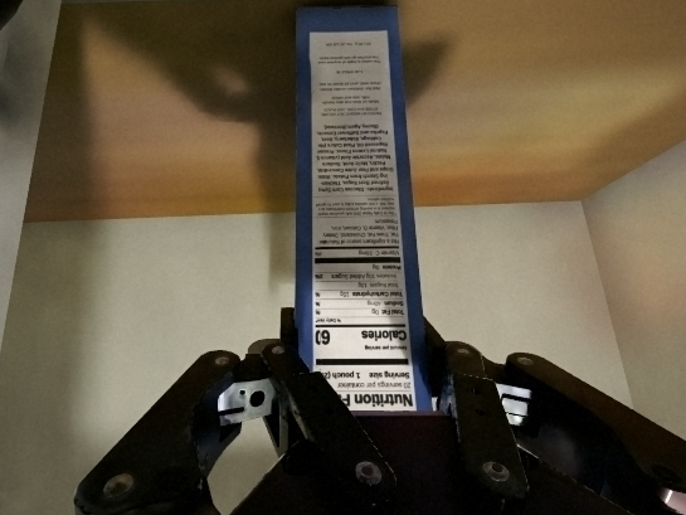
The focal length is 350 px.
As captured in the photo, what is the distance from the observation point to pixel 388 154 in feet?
0.536

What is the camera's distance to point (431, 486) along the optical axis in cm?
7.5

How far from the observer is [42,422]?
13.23 inches

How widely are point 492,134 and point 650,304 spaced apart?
0.813ft

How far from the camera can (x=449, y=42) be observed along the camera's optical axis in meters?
0.221

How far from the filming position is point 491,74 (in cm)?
25.1

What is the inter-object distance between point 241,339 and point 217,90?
0.257m

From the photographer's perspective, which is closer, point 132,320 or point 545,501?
point 545,501

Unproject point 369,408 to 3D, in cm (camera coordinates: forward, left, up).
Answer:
(13.2, -0.8, -5.6)

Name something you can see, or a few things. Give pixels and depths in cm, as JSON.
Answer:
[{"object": "blue box", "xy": [343, 232], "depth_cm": 15.1}]

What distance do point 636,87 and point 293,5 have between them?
251mm

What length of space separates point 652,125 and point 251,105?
33.1 centimetres

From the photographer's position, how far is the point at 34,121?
0.378ft

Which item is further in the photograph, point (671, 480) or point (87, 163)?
point (87, 163)

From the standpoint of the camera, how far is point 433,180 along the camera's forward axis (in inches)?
15.35

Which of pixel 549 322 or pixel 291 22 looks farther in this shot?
pixel 549 322

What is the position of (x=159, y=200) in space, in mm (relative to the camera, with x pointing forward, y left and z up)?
(373, 207, 63)

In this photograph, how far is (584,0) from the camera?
0.207 metres
